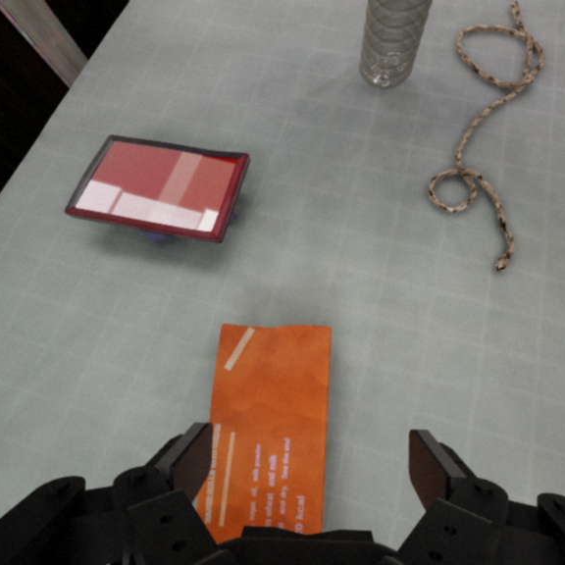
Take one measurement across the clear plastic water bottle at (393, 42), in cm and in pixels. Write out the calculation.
True span ≈ 5.7 cm
Edges: (363, 38), (418, 46)
Span in the image = √((418 − 363)² + (46 − 38)²) = 56 px
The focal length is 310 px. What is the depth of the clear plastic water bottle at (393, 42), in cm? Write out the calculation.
Depth = focal length × true span / span in the image = 310 × 5.7 / 56 = 31.6 cm
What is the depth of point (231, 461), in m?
0.204
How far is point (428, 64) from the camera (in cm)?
36.5
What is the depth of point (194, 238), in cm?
26.0
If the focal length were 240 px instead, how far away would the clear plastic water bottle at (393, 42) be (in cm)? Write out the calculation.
Depth = focal length × true span / span in the image = 240 × 5.7 / 56 = 24.4 cm
